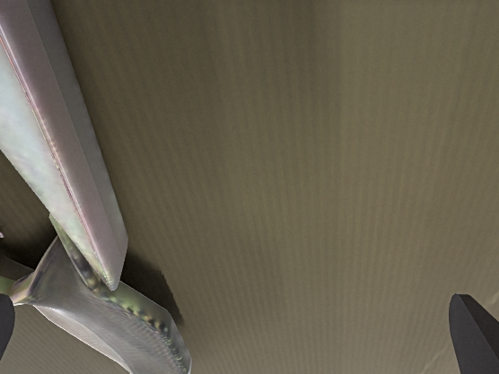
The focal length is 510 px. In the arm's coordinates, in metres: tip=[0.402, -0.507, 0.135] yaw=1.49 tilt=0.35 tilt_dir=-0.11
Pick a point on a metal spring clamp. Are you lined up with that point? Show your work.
Metal spring clamp: pixel (91, 237)
Spot straight below the gripper: (254, 65)
Gap right in the picture ≈ -0.044 m
Gap up in the picture ≈ -0.039 m
Picture right, in the arm's axes = (cos(yaw), sin(yaw)) = (cos(1.49), sin(1.49)) = (0.081, 0.997)
Picture up, in the arm's axes = (-sin(yaw), cos(yaw)) = (-0.997, 0.081)
Move = gap right × picture right + gap up × picture up = -0.044 × (0.081, 0.997) + (-0.039) × (-0.997, 0.081) = (0.035, -0.047) m
Goal = tip + move = (0.402, -0.507) + (0.035, -0.047) = (0.437, -0.554) m
Length of the move = √(0.035² + (-0.047)²) = 0.059 m
Lined up (within 0.02 m)? 0.059 ≥ 0.02, so no
